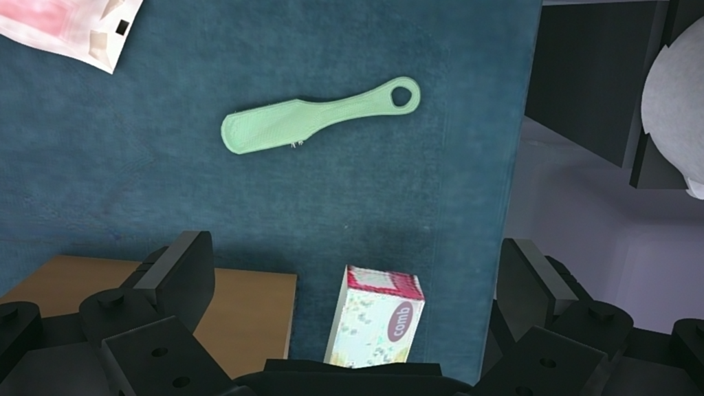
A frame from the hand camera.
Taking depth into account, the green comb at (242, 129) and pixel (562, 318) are 34 centimetres apart.
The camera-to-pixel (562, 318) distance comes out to 10 centimetres.
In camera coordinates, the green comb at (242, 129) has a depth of 40 centimetres.
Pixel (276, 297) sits 43 centimetres from the camera.
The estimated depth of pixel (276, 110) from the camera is 40 centimetres.
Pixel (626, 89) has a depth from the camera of 44 centimetres.
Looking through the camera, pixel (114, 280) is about 43 centimetres away.
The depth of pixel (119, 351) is 8 centimetres.
